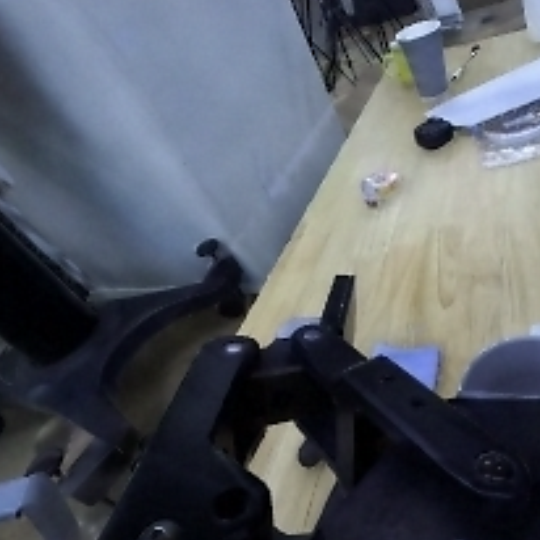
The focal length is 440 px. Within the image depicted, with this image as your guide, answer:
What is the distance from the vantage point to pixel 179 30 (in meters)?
1.450

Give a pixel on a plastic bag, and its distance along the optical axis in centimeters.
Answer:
(538, 116), 58.8 centimeters

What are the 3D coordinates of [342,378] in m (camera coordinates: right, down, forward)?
(0.017, 0.022, 0.094)

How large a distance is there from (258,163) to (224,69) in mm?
350

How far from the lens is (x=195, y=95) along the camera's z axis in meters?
1.498

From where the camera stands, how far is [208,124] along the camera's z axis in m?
1.540

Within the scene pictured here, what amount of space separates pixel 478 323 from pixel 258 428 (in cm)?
37.2

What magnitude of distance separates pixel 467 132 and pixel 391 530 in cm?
75.3

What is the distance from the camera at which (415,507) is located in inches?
2.75

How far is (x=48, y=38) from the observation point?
51.93 inches

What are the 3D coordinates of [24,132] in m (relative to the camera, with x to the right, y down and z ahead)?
(-0.715, -0.469, 1.666)

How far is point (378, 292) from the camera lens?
0.524 meters

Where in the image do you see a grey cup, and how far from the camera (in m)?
(415, 48), 0.755 m

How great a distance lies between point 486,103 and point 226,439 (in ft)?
2.540

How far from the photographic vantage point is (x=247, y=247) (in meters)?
1.683

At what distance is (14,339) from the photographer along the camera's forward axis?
1525mm
